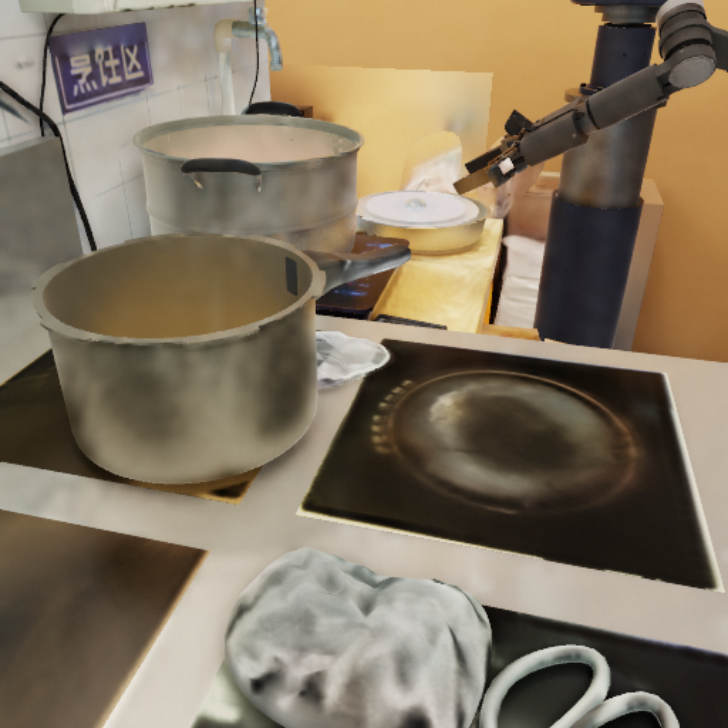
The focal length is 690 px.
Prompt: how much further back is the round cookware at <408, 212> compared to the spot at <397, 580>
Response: 78.8 centimetres

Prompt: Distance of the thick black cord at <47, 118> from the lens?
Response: 80.1 centimetres

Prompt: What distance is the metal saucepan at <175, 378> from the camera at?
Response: 50.1 centimetres

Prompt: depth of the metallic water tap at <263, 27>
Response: 116.1 centimetres

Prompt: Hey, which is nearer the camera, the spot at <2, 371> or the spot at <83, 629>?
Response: The spot at <83, 629>

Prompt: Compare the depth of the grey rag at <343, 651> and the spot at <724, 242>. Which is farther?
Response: The spot at <724, 242>

